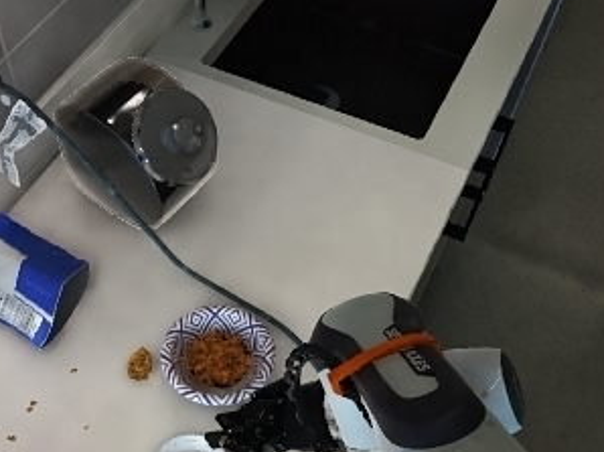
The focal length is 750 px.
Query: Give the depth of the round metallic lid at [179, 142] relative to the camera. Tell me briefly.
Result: About 984 millimeters.
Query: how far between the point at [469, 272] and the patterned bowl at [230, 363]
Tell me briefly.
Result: roughly 1344 millimeters
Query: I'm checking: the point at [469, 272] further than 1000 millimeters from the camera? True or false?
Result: true
